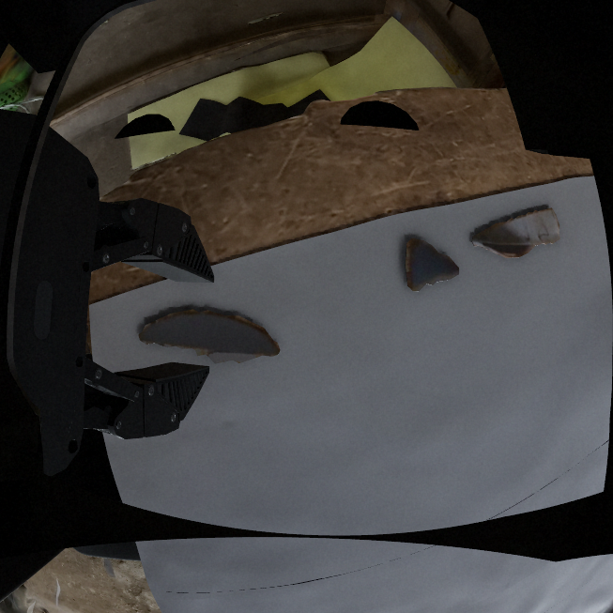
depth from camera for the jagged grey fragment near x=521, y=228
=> 255 mm
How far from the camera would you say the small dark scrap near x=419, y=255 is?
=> 251 mm
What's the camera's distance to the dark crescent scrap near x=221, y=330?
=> 247 mm
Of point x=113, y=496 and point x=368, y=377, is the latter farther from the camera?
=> No
